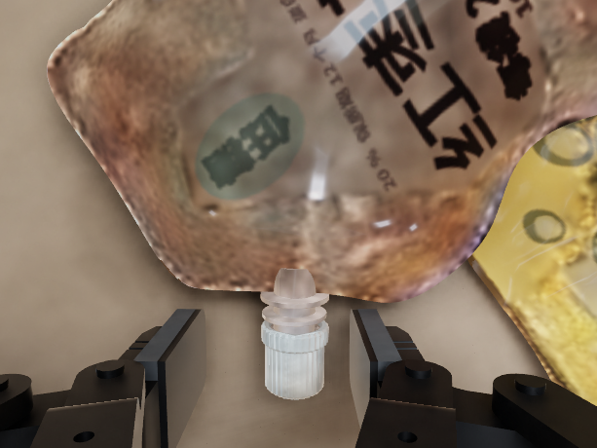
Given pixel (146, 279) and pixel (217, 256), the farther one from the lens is pixel (146, 279).
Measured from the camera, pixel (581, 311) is 14 cm away.
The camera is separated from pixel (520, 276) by 14 cm.
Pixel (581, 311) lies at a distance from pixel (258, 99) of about 10 cm.
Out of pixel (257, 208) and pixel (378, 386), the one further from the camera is pixel (257, 208).
